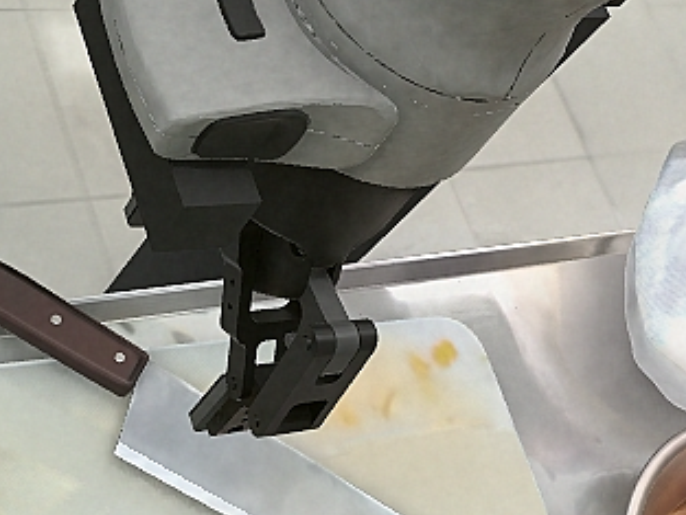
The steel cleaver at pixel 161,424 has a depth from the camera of 32 in.
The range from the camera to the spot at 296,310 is 21 in.
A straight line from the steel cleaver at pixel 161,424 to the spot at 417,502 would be 7 in long.
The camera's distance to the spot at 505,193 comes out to 91 in.
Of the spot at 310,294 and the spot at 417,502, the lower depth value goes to the spot at 310,294.
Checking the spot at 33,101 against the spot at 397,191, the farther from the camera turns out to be the spot at 33,101.
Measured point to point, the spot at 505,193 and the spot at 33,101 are 30 in apart.
